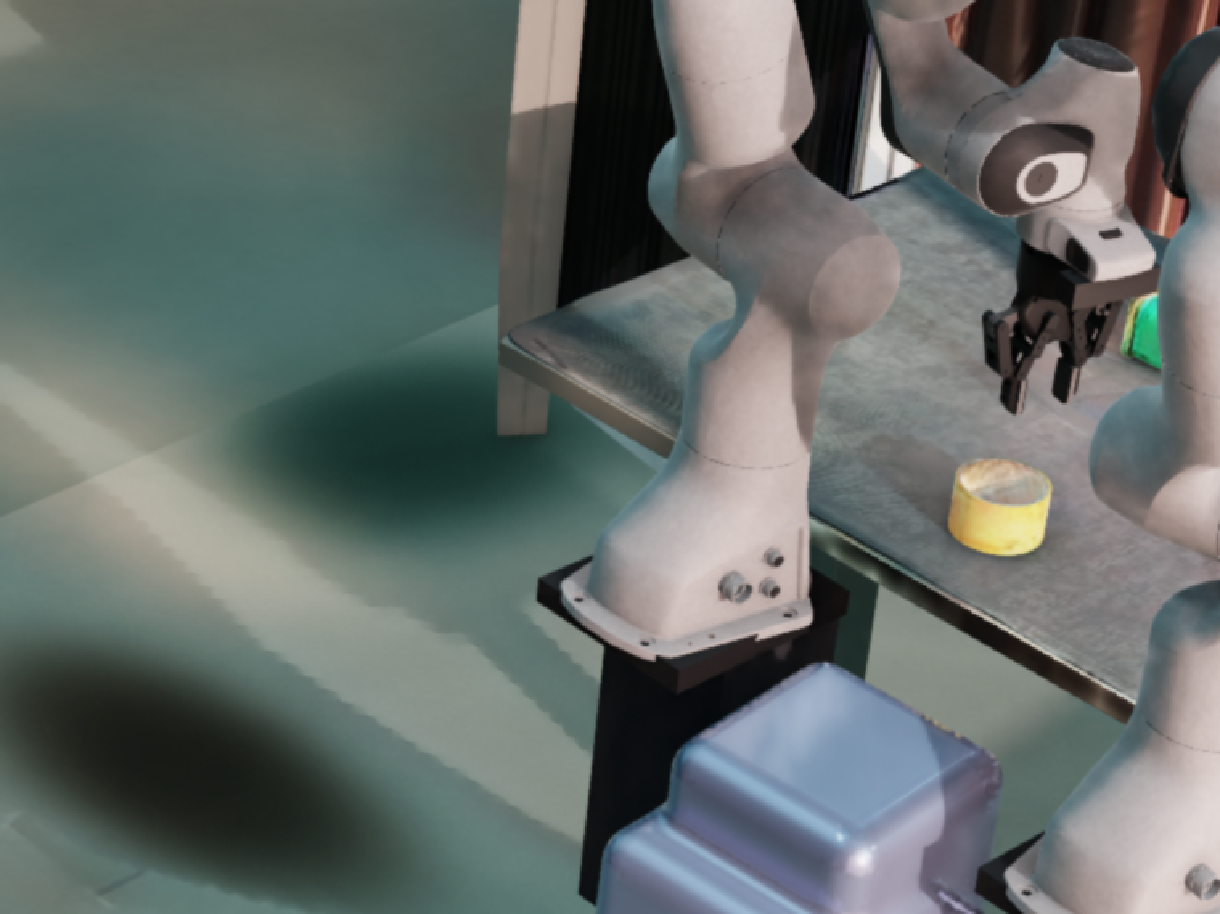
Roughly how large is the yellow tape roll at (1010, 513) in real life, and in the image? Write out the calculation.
True size ≈ 8.6 cm
Opposite edges: (951, 498), (1047, 513)
Size in pixels = √((1047 − 951)² + (513 − 498)²) = 97 px
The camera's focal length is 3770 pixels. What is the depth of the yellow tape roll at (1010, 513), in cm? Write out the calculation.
Distance from the camera = focal length × true size ÷ size in pixels = 3770 × 8.6 ÷ 97 = 334.2 cm
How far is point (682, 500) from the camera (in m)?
3.112
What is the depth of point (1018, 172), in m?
3.099
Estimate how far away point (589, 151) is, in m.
4.617
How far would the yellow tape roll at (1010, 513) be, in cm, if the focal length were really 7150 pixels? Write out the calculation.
Distance from the camera = focal length × true size ÷ size in pixels = 7150 × 8.6 ÷ 97 = 633.9 cm
